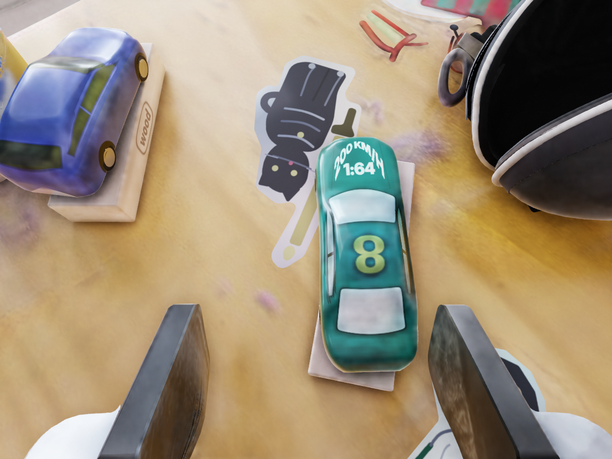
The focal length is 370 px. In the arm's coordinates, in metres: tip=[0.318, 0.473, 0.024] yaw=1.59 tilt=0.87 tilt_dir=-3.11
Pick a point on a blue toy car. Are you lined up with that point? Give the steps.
Blue toy car: at (78, 139)
Spot straight below the gripper: (320, 330)
Error right in the picture ≈ -0.075 m
Error up in the picture ≈ 0.056 m
Picture right, in the arm's axes = (cos(yaw), sin(yaw)) = (cos(1.59), sin(1.59)) = (-0.019, 1.000)
Picture up, in the arm's axes = (-sin(yaw), cos(yaw)) = (-1.000, -0.019)
Move = error right × picture right + error up × picture up = -0.075 × (-0.019, 1.000) + 0.056 × (-1.000, -0.019) = (-0.055, -0.076) m
Target = tip + move = (0.318, 0.473) + (-0.055, -0.076) = (0.263, 0.397) m
Distance to move = √((-0.055)² + (-0.076)²) = 0.094 m
Lined up (within 0.02 m)? 0.094 ≥ 0.02, so no
